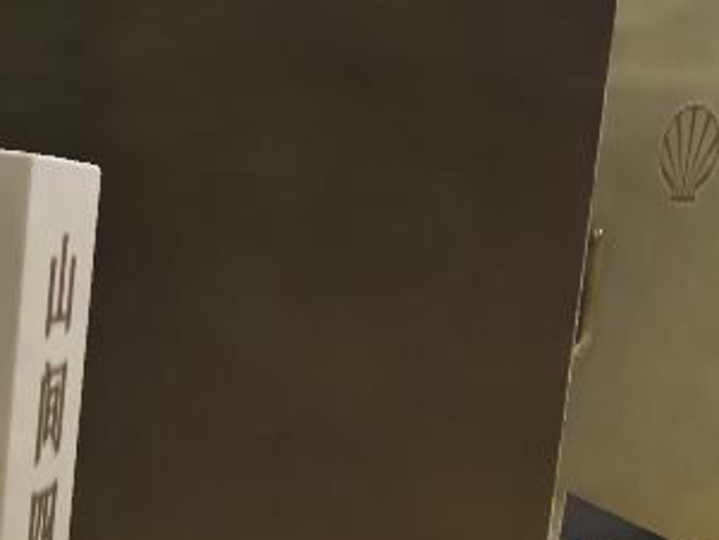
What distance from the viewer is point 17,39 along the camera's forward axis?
324 millimetres

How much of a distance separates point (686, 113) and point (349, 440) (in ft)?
1.035

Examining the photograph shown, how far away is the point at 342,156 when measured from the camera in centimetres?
30.9

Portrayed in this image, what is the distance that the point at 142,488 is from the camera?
320mm

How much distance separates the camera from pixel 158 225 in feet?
1.044

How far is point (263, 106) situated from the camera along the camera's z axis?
0.313 metres

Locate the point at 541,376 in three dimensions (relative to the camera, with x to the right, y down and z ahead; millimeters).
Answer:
(43, 25, 301)

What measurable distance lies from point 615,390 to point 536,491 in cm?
30.6

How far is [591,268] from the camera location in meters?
0.621

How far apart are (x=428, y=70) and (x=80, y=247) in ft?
0.314

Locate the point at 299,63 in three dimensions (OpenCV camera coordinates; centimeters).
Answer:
(-1.4, -4.8, 31.1)

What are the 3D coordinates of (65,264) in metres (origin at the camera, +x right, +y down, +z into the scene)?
(-0.055, -0.001, 0.248)

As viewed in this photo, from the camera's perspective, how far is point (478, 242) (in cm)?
30.3

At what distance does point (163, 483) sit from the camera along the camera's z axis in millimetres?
319

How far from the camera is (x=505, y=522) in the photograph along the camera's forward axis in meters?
0.303

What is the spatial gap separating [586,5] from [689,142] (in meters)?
0.281
